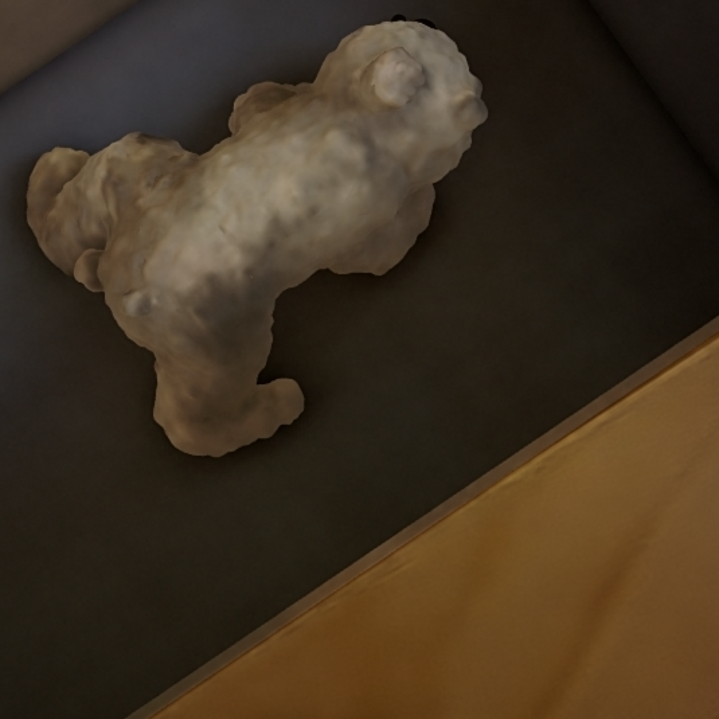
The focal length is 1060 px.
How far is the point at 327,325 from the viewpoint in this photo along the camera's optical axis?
0.452 metres

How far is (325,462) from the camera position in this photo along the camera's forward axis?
44.9cm

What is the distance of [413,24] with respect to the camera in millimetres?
392

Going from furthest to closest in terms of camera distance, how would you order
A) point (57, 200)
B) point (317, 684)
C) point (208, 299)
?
point (57, 200) > point (208, 299) > point (317, 684)

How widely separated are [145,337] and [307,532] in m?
0.117

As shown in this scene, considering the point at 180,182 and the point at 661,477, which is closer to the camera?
the point at 661,477

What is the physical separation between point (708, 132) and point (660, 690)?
0.279 m

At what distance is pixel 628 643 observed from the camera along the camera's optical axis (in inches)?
8.69

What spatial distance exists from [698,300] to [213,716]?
12.08 inches

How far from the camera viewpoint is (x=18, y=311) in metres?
0.452

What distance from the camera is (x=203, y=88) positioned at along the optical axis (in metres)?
0.457

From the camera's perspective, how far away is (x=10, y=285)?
452mm

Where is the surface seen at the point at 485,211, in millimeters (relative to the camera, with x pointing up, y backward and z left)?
(63, -454, -54)

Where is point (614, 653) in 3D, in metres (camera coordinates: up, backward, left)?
(-0.061, -0.221, -0.053)

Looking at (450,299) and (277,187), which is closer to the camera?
(277,187)

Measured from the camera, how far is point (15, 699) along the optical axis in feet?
1.456

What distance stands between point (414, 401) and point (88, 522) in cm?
14.9
